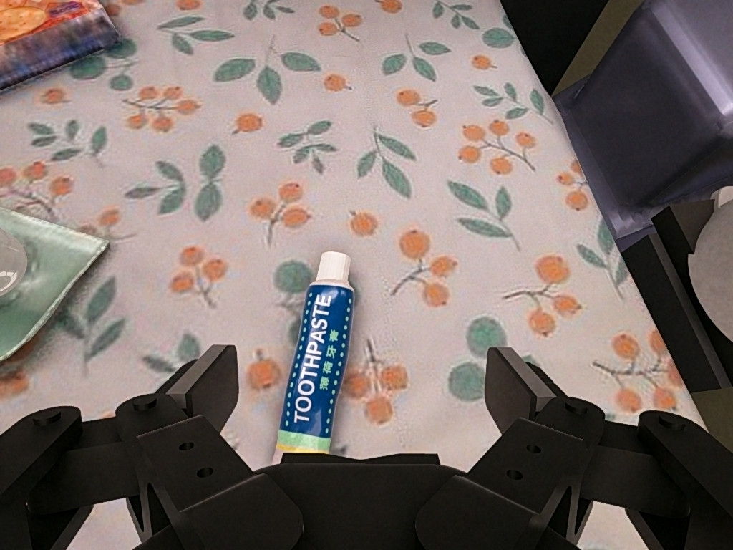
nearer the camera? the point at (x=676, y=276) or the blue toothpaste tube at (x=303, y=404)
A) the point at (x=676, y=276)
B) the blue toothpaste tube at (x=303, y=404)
B
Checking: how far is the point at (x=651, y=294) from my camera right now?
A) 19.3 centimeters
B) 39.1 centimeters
B
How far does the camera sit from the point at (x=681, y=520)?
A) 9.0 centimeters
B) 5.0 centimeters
A
